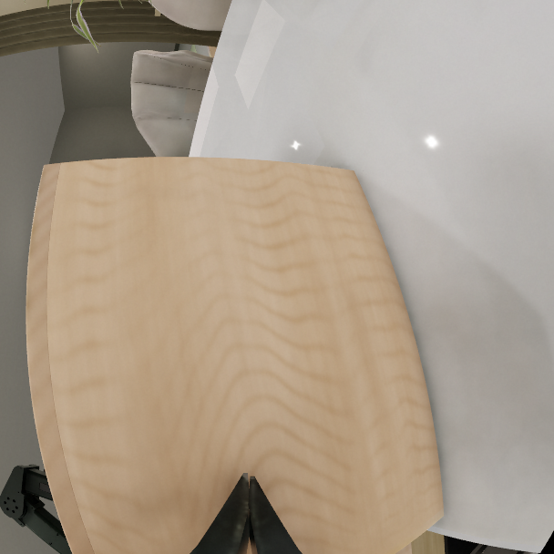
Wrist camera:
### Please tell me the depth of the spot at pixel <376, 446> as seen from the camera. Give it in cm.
13.7 centimetres

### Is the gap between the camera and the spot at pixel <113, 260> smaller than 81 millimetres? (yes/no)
no

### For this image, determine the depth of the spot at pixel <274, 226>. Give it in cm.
16.2 centimetres

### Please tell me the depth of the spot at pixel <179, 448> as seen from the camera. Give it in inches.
4.1 inches

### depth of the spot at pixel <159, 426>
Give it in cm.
10.4 centimetres

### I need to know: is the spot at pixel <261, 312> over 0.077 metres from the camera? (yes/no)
yes

